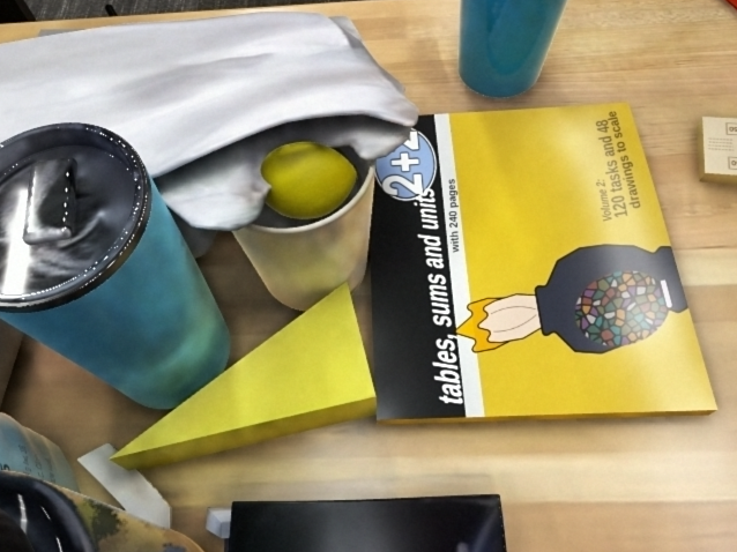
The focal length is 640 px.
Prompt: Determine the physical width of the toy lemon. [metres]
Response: About 0.044 meters

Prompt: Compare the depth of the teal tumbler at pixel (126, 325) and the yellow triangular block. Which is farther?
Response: The yellow triangular block

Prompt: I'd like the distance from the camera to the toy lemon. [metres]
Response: About 0.313 meters

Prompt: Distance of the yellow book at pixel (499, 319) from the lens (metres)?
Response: About 0.395 meters

